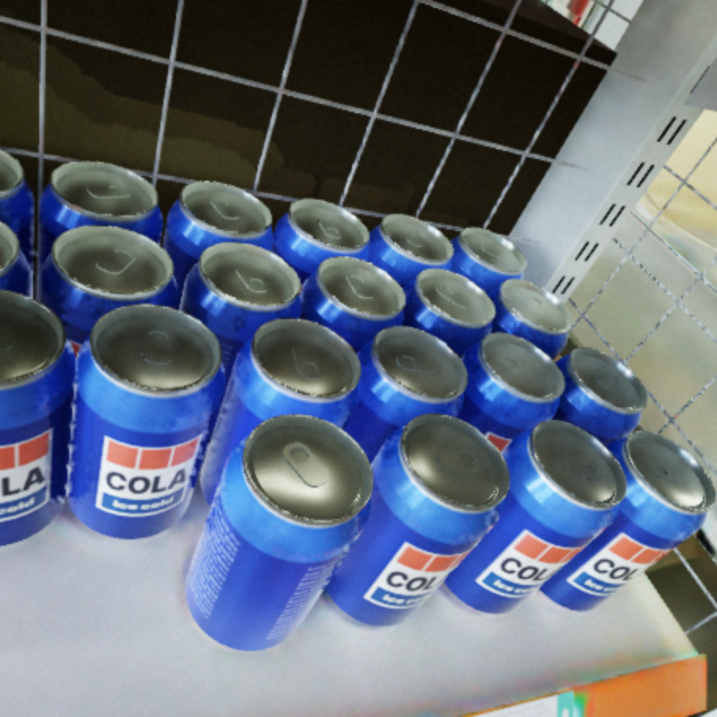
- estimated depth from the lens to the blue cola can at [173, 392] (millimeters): 246
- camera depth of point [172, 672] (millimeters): 271
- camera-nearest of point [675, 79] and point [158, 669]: point [158, 669]
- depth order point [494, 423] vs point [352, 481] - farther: point [494, 423]
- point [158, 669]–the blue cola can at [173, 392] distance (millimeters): 130
